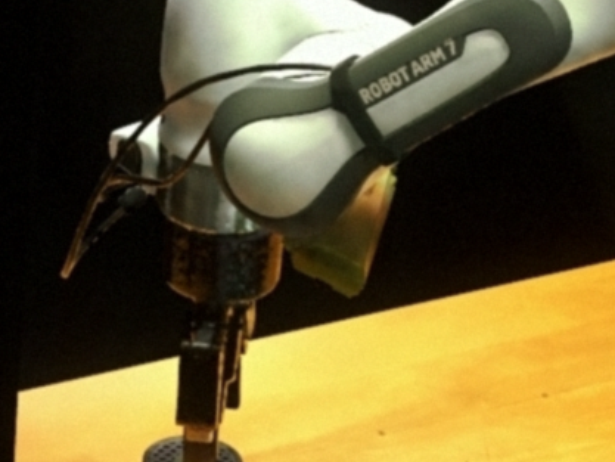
I need to know: is the spot at pixel (154, 285) nearer the camera than the spot at pixel (168, 3) is?

no

The spot at pixel (289, 390): how much farther than the spot at pixel (449, 18)?

2.3 feet

From the camera's point of view, is the spot at pixel (27, 73) or the spot at pixel (323, 16) farther away?

the spot at pixel (323, 16)

Tell me how far into the scene the spot at pixel (488, 378) sits, measured from the camera.

14.0 feet

